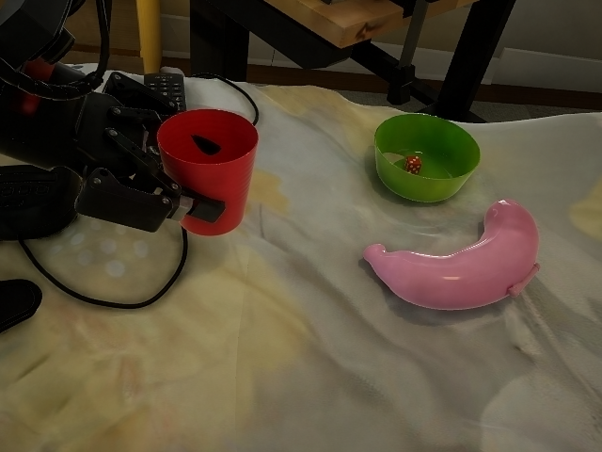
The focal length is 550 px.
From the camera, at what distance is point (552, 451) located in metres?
0.421

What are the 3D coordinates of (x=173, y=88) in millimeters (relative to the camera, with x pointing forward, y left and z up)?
(681, 158, 171)

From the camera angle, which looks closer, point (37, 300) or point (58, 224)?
point (37, 300)

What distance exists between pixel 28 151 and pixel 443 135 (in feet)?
1.528

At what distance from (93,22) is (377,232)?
1.238 metres

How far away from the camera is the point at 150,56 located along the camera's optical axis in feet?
5.752

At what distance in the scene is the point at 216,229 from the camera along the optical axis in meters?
0.448

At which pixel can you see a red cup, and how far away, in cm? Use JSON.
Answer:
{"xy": [208, 181], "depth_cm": 40.4}

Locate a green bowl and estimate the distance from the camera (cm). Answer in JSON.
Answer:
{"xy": [452, 163], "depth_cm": 66.3}

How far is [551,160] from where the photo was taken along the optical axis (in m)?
0.692

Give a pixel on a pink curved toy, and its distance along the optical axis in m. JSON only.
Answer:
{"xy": [515, 249], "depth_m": 0.486}

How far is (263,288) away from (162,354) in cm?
10.7

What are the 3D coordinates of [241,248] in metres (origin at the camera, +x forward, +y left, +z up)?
(0.524, 0.057, -0.021)

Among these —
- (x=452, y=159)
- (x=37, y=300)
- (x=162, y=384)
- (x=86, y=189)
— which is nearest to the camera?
(x=86, y=189)

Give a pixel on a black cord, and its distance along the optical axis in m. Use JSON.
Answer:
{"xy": [162, 293], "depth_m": 0.490}

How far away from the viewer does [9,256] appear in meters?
0.494

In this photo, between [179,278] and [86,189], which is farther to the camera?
[179,278]

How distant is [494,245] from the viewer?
488 millimetres

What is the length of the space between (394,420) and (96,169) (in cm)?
28.9

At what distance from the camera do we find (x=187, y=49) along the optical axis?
2.029m

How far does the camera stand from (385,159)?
1.943 ft
